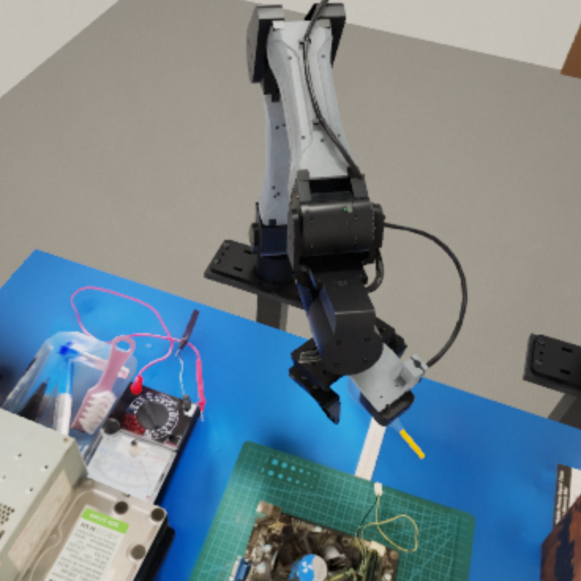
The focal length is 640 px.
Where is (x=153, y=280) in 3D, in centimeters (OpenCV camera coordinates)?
(-41.9, -3.4, 194.5)

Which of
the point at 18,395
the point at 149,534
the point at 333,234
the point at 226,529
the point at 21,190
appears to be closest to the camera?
the point at 333,234

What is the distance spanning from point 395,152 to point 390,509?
1.836 meters

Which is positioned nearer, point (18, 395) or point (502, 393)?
point (18, 395)

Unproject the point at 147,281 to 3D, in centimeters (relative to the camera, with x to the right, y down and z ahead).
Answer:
(-43.7, -2.9, 193.9)

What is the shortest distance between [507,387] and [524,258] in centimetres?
52.2

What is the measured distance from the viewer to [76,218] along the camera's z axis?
2.095m

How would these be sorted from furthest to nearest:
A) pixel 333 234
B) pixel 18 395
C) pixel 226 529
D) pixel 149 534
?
pixel 18 395, pixel 226 529, pixel 149 534, pixel 333 234

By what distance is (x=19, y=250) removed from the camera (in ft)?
6.527

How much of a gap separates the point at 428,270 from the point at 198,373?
1.294 m

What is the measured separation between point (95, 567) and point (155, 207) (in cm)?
162.1

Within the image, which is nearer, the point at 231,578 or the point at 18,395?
the point at 231,578

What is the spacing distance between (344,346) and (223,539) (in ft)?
1.092

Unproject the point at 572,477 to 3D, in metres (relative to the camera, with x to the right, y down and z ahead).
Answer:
(0.359, 0.238, 0.835)

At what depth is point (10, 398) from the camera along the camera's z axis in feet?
2.685

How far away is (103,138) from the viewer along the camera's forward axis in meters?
2.377

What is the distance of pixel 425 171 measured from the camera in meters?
2.362

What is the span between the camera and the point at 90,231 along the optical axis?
2061 millimetres

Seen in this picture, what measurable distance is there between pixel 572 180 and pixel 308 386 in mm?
2035

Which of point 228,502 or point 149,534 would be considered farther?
point 228,502

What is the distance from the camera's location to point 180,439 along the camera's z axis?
80.7 cm

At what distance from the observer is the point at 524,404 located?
1745mm

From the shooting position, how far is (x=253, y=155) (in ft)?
7.751
